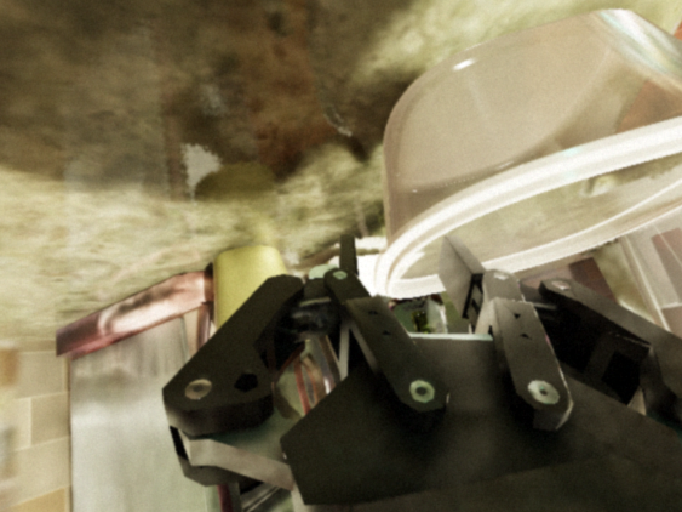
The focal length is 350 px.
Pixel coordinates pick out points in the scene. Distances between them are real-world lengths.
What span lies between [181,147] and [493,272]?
0.508 ft

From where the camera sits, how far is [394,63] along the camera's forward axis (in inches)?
6.33

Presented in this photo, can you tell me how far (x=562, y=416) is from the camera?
7.0 cm

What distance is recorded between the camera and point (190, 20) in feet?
0.39

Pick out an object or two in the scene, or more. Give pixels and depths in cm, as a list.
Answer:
- clear container (527, 191): 11.8 cm

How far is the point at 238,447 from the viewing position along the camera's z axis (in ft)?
0.24

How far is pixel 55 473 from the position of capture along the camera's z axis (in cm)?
37.6

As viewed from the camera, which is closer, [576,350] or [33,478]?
[576,350]

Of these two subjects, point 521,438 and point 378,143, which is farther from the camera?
point 378,143

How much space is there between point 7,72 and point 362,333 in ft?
0.49

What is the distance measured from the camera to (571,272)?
1.05 m

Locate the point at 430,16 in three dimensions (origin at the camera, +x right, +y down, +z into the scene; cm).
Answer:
(3.6, -9.6, 14.3)

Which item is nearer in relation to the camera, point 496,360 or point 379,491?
point 379,491

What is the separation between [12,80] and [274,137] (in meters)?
0.10

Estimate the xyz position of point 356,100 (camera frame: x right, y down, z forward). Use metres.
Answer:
(0.008, -0.078, 0.176)

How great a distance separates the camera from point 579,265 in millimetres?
1044

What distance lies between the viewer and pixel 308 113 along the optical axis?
0.18 m

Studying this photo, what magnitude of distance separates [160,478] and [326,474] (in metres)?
0.33
